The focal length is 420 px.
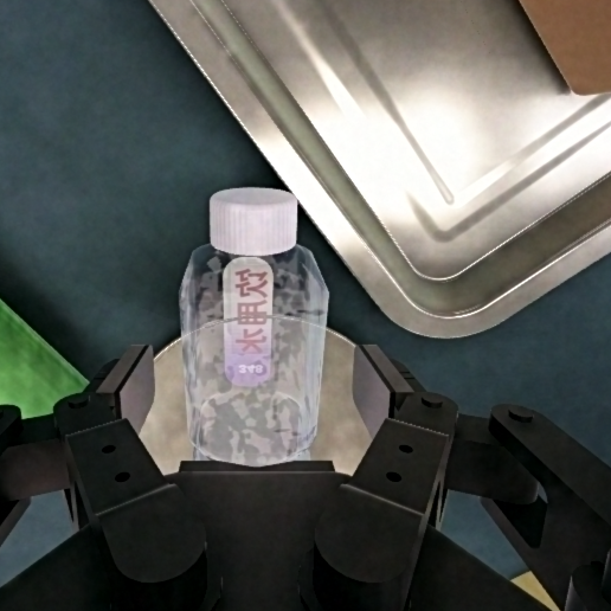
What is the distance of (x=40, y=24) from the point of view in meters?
0.138

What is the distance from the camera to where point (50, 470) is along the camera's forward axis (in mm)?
95

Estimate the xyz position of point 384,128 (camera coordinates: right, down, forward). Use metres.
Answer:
(0.030, -0.072, 0.169)

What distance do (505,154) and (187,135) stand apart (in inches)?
5.11

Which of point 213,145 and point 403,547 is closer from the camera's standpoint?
point 403,547

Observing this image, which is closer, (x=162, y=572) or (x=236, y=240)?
(x=162, y=572)

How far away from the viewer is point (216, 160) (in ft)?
0.545

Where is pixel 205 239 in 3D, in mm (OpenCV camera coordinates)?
(-45, -30, 178)

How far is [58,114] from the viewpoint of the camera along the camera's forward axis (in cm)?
15.0

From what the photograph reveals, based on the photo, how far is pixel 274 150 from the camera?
152 millimetres

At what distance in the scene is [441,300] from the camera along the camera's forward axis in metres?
0.192

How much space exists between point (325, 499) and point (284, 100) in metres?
0.138

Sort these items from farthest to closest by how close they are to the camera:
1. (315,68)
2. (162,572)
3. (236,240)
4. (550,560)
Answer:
(315,68) → (236,240) → (550,560) → (162,572)

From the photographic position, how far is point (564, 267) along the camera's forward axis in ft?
0.611

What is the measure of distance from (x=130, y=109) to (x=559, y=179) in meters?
0.179

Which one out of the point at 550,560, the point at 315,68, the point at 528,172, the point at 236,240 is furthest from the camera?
the point at 528,172

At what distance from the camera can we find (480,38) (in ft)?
0.530

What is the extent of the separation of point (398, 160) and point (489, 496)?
12.3cm

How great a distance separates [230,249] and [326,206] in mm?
51

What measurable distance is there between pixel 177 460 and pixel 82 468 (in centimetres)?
15.8

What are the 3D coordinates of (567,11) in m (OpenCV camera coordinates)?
(0.082, -0.095, 0.140)

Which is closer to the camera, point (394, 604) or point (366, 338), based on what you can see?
point (394, 604)

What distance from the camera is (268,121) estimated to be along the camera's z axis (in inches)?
5.81
